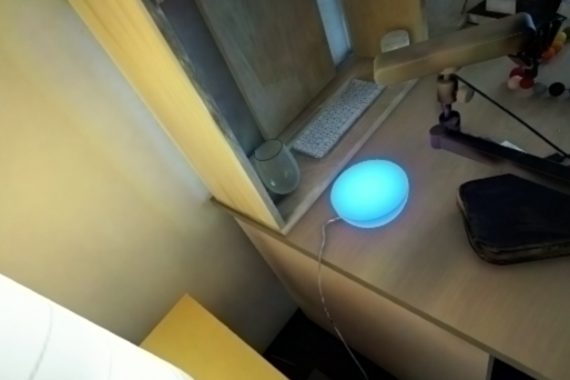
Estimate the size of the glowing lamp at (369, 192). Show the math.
Actual size: about 14.4 cm
Edges: (343, 219), (398, 165)
Size in the image = sqrt((398 - 343)^2 + (219 - 165)^2) = 77 px
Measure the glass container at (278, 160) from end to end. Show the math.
Actual size: about 12.2 cm
Edges: (264, 141), (289, 192)
Size in the image = sqrt((289 - 264)^2 + (192 - 141)^2) = 57 px
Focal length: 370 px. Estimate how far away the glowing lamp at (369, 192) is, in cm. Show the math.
Depth = focal length * actual size / size in the image = 370 * 14.4 / 77 = 69.2 cm
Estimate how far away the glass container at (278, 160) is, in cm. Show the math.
Depth = focal length * actual size / size in the image = 370 * 12.2 / 57 = 79.2 cm
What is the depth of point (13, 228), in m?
0.67
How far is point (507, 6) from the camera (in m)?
0.92
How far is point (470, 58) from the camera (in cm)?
43.7
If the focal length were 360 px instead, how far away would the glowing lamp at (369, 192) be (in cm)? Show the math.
Depth = focal length * actual size / size in the image = 360 * 14.4 / 77 = 67.3 cm
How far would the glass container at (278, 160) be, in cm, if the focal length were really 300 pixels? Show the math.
Depth = focal length * actual size / size in the image = 300 * 12.2 / 57 = 64.2 cm
